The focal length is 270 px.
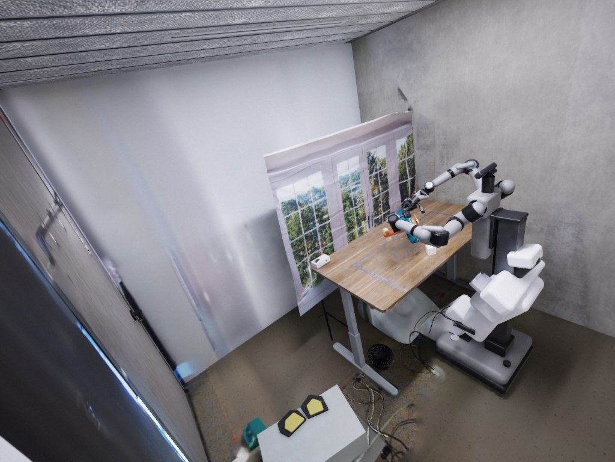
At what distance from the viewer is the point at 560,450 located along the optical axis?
150.5 centimetres

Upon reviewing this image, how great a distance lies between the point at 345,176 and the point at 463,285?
1742 mm

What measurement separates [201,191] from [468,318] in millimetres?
2210

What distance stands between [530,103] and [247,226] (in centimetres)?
230.6

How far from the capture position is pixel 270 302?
9.329ft

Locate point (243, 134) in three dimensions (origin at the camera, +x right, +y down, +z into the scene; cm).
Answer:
(-53.8, -81.1, 227.9)

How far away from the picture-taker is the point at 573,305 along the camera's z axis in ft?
6.91

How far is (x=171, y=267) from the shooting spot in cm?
217.9

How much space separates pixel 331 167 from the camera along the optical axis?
198.9 cm

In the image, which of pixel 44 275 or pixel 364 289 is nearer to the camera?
pixel 44 275

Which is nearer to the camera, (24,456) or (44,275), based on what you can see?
(24,456)

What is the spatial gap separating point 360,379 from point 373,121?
2.03 m

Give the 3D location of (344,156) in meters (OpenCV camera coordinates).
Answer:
(0.279, -0.560, 2.045)

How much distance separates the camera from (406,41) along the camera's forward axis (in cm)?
228.2

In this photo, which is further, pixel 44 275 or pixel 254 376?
pixel 254 376

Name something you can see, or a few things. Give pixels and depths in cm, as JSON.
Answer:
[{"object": "floor fan", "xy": [384, 353], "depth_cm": 219.2}]

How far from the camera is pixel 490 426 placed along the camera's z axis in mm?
1672

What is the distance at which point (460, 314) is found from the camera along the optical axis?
196.1 cm
